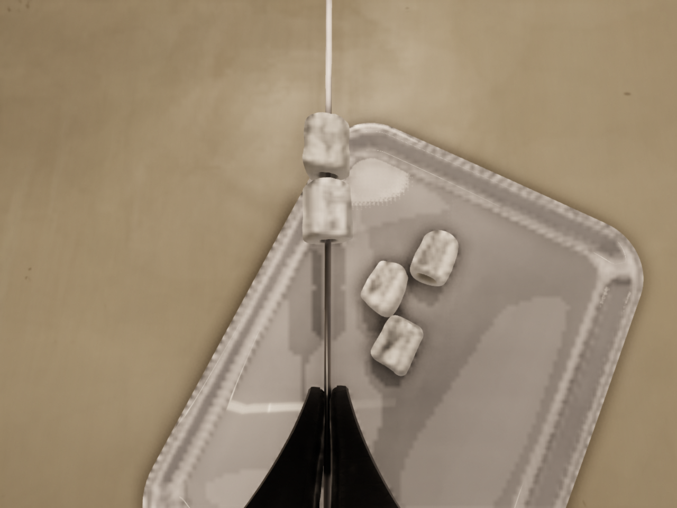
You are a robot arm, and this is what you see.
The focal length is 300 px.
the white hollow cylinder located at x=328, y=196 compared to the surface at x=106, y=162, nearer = the white hollow cylinder located at x=328, y=196
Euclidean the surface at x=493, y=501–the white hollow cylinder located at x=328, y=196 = 179 mm
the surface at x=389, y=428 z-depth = 159 mm
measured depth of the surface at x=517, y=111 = 193 mm
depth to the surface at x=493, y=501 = 155 mm
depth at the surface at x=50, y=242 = 185 mm
